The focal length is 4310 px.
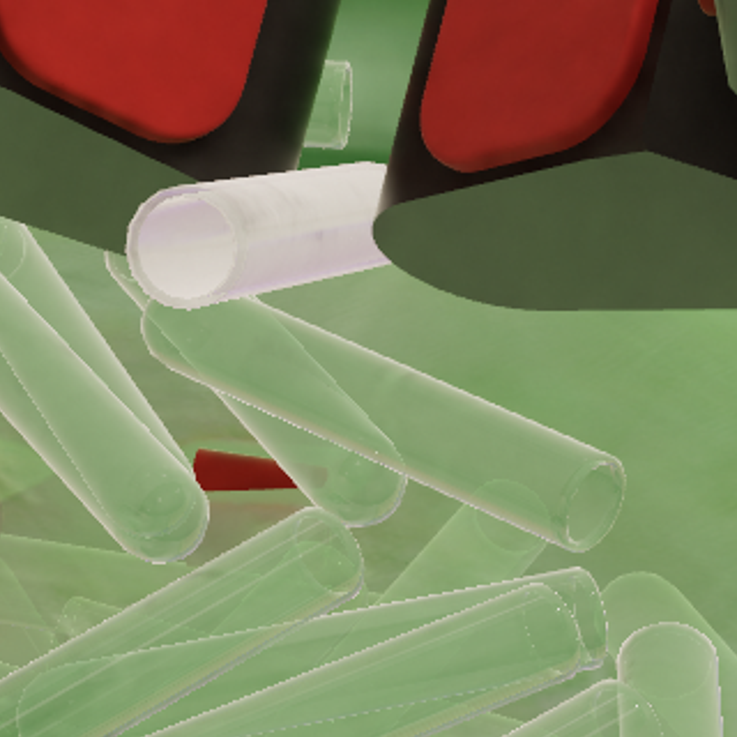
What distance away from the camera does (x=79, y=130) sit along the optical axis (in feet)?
1.43

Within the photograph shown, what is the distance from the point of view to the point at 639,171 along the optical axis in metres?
0.41

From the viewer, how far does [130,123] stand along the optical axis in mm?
436

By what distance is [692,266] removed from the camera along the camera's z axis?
43.2 cm

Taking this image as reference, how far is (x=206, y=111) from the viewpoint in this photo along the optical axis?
1.446ft

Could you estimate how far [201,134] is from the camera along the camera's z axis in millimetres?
441

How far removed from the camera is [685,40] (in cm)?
41.5

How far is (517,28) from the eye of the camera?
16.88 inches
